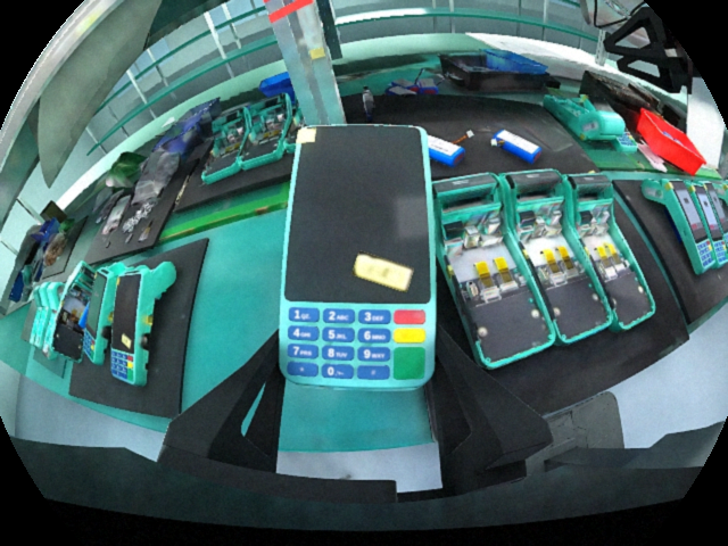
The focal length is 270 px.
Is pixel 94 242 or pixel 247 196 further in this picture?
pixel 94 242

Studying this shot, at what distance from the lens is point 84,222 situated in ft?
1.81

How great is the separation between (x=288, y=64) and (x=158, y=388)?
1.238ft

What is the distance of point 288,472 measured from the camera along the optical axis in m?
0.80

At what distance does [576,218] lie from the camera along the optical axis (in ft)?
0.72

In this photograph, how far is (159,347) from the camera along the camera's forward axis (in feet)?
0.86

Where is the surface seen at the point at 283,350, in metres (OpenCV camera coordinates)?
(-0.037, 0.036, 0.117)

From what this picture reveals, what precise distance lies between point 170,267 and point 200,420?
32.8 centimetres

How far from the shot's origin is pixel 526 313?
199 millimetres

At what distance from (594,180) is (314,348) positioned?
31.6cm

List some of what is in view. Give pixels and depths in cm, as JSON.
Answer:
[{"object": "black mat", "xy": [117, 246], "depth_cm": 38.2}, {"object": "open payment terminal", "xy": [493, 282], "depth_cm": 22.4}, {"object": "teal payment terminal", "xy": [372, 327], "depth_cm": 11.9}]

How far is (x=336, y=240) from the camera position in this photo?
127 millimetres

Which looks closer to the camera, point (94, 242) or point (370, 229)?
point (370, 229)

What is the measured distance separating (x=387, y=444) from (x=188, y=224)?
1.360 feet

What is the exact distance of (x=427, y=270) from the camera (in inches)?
4.85

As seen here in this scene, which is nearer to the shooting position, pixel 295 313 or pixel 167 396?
pixel 295 313

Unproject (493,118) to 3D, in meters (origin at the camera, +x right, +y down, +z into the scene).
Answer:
(0.218, -0.260, 0.367)

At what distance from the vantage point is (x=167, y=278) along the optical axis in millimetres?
299
